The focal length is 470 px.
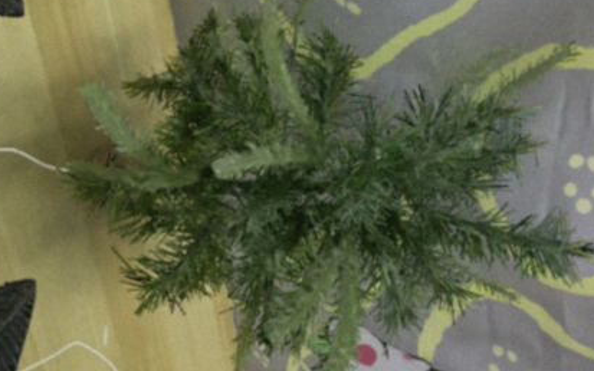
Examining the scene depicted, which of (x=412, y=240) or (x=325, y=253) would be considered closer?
(x=325, y=253)

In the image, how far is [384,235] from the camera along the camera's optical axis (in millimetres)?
306

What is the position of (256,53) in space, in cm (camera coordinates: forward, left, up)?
(35.6, 3.1, 10.2)

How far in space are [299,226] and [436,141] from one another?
0.320 ft

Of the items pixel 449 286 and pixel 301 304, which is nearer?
pixel 301 304

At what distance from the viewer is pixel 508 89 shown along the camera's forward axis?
0.315 m

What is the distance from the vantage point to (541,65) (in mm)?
309

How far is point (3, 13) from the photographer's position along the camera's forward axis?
14.6 centimetres

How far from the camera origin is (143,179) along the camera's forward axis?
26.7 cm

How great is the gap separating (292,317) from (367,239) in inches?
2.88

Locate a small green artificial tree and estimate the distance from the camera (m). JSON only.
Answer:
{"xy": [117, 170], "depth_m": 0.263}

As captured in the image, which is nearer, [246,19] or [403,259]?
[403,259]

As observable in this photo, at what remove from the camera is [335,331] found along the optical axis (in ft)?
0.884

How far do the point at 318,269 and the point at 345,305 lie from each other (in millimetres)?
28

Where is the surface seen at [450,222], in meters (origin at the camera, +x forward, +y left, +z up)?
(0.288, -0.087, -0.020)

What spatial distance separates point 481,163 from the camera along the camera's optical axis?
1.041 feet

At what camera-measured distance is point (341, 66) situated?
0.938 ft

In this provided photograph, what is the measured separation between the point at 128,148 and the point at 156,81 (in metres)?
0.053
